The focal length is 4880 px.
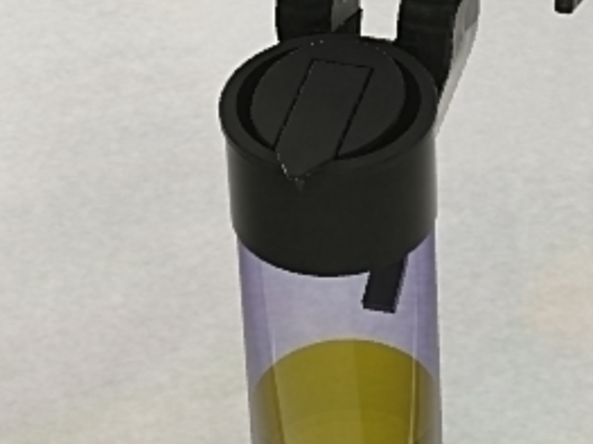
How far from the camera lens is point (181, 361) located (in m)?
1.894

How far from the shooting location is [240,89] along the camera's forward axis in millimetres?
1665

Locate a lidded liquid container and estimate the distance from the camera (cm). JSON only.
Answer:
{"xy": [359, 413], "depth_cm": 170.5}

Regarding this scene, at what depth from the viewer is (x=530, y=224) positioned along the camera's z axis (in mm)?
1952

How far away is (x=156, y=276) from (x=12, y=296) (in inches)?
2.27

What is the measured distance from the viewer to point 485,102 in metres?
2.014

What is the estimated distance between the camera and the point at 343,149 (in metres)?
1.635

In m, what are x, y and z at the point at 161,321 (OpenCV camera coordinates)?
(-0.053, 0.039, 1.913)

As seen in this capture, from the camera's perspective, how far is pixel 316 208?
164.1cm

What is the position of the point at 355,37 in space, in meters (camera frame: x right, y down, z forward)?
(0.020, -0.064, 1.682)

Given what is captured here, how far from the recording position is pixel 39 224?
6.437ft

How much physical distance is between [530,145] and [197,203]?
0.140 m

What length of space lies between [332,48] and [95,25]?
15.75 inches

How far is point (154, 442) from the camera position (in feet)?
6.095

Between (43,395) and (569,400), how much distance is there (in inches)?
7.96
